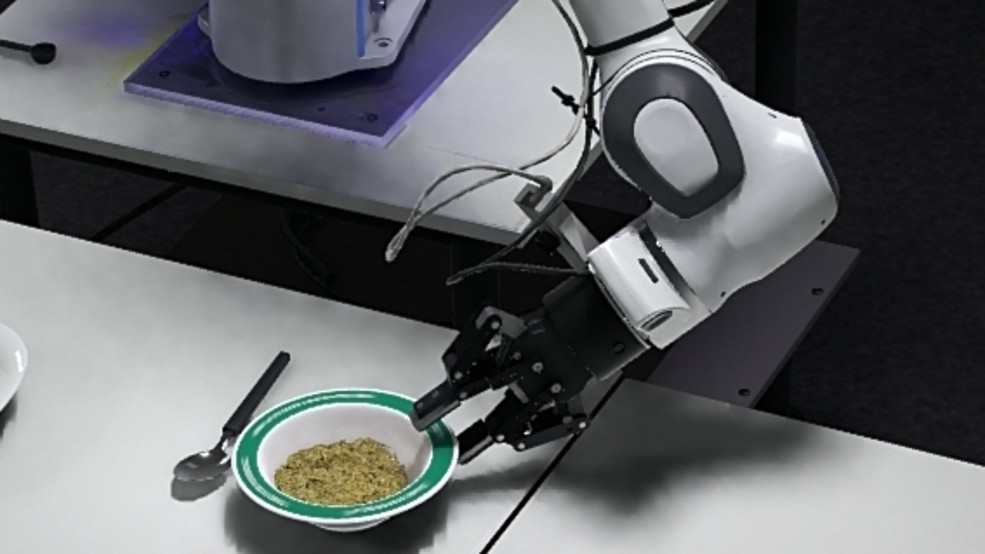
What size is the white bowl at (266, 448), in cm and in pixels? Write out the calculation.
Physical span ≈ 16.7 cm
Opposite edges: (231, 460), (456, 460)
Span in pixels = 456 - 231 = 225 px
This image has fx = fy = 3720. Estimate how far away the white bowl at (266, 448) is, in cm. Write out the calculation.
Distance = focal length × physical span / span in pixels = 3720 × 16.7 / 225 = 276.1 cm
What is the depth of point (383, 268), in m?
3.66
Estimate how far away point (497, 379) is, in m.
2.71
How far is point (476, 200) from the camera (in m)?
3.05
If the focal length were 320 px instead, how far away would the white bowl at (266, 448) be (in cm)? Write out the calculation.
Distance = focal length × physical span / span in pixels = 320 × 16.7 / 225 = 23.8 cm
